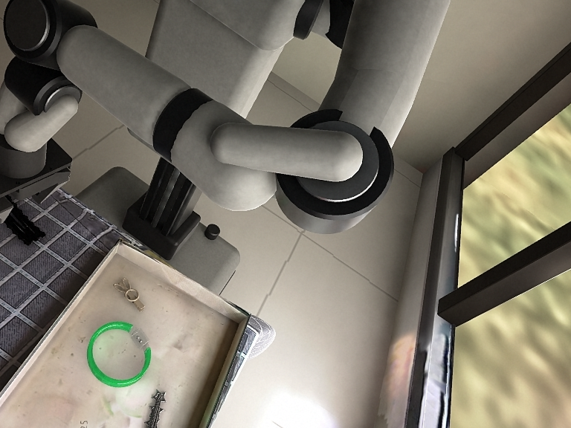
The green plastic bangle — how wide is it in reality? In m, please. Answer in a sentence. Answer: For the green plastic bangle, the width is 0.074 m.
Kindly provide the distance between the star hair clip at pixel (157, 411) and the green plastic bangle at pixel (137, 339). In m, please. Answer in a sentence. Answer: The 3D distance between the star hair clip at pixel (157, 411) and the green plastic bangle at pixel (137, 339) comes to 0.087 m.
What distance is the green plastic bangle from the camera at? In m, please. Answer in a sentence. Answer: The depth of the green plastic bangle is 0.528 m.
